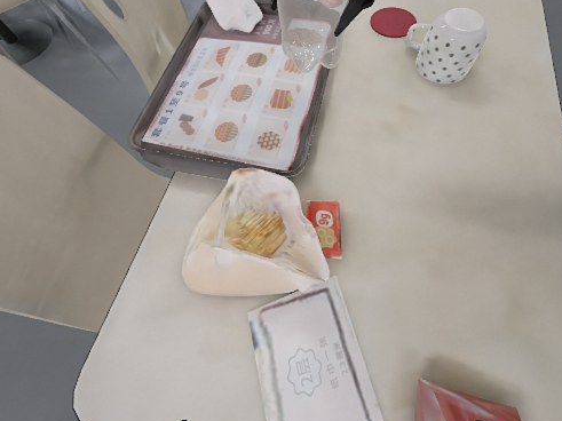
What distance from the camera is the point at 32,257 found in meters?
0.524

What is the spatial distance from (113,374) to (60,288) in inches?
12.93

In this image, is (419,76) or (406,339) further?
(419,76)

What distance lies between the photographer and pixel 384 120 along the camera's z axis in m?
0.470

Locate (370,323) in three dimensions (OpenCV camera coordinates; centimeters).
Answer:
(11.1, 13.8, 34.8)

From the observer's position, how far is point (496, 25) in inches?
21.37

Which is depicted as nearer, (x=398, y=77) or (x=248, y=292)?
(x=248, y=292)

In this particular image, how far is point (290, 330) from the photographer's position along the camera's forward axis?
1.144 ft

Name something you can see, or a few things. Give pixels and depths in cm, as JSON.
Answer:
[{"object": "white napkin", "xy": [223, 9], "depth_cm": 56.8}, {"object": "brown food tray", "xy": [145, 150], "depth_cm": 45.7}, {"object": "printed tray liner", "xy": [236, 87], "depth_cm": 51.4}, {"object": "red round coaster", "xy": [395, 23], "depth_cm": 56.0}, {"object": "cream food wrapper", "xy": [243, 272], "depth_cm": 33.4}]

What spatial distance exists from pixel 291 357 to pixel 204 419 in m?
0.114

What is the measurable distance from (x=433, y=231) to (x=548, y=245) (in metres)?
0.148

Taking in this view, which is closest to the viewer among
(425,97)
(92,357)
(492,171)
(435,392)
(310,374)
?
(435,392)

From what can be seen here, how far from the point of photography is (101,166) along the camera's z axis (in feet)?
2.103

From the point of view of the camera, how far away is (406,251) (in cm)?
38.0

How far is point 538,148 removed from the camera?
42.6cm

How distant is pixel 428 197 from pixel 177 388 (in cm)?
40.7

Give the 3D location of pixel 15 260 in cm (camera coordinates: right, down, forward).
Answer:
(-43.5, 8.2, 49.6)

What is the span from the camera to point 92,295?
662mm
